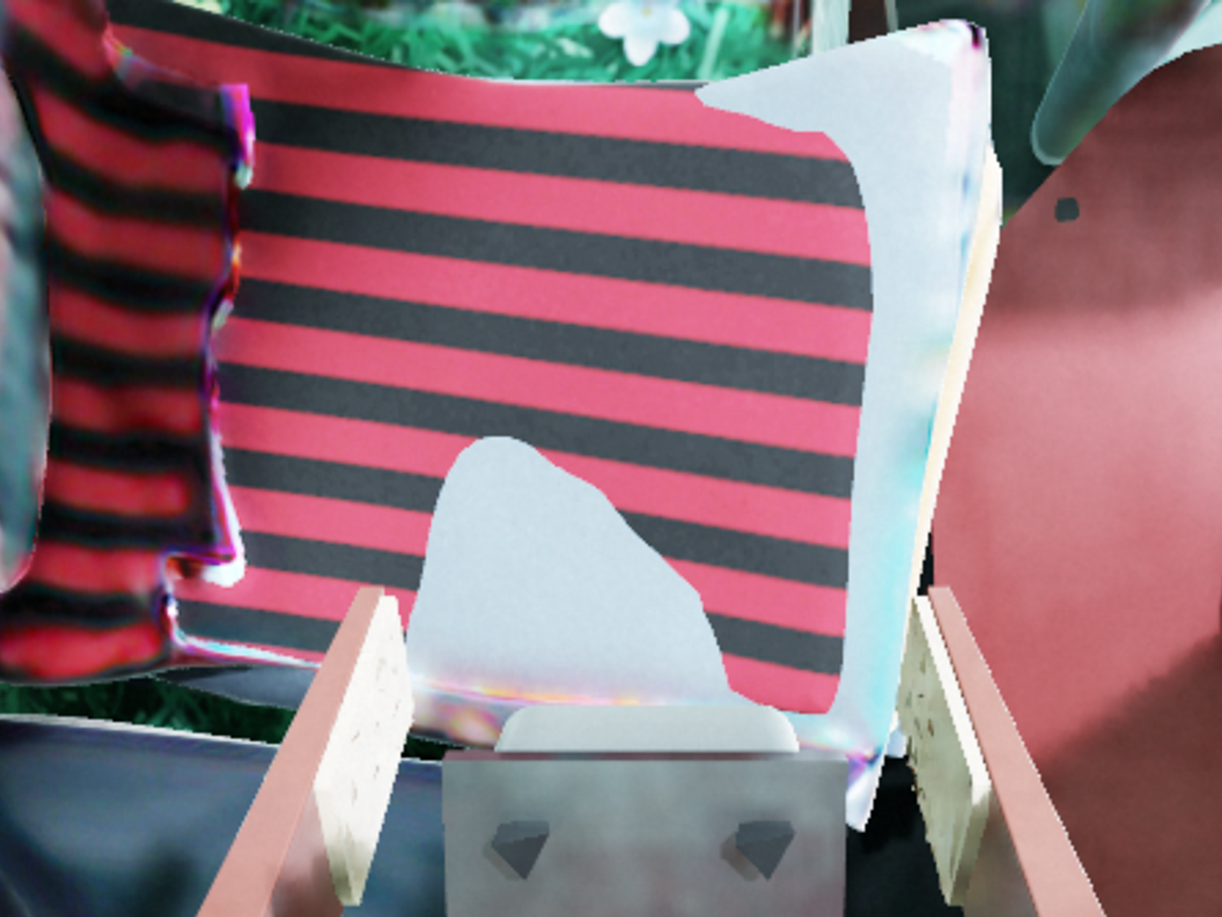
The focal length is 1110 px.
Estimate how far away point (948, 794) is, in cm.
14.2
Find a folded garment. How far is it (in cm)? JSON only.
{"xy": [26, 393], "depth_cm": 32.9}
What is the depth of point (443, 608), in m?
0.342
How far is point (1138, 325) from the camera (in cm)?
58.8
